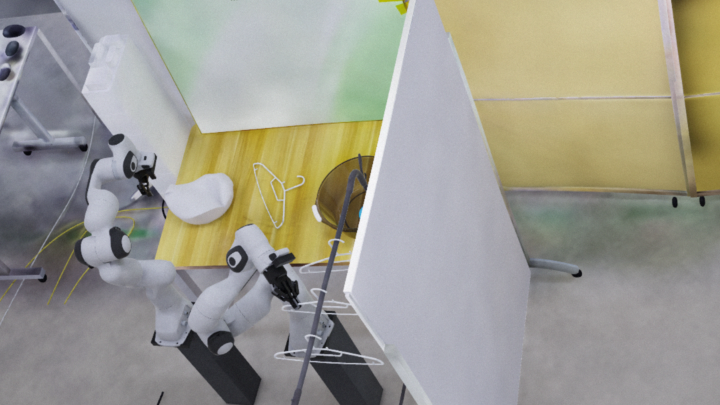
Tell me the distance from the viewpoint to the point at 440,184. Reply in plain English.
The photo places the point at 440,184 at a depth of 4.22 m.
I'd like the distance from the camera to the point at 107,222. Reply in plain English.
The distance between the camera and the point at 107,222 comes out to 4.60 m.
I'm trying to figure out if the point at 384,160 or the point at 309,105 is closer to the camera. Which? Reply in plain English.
Between the point at 384,160 and the point at 309,105, the one that comes first in depth is the point at 384,160.
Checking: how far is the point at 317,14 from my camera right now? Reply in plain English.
From the lens, the point at 317,14 is about 5.08 m away.
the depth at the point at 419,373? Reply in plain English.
The camera sees the point at 419,373 at a depth of 3.97 m.
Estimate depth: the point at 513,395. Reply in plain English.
As far as I can tell, the point at 513,395 is 5.14 m from the camera.
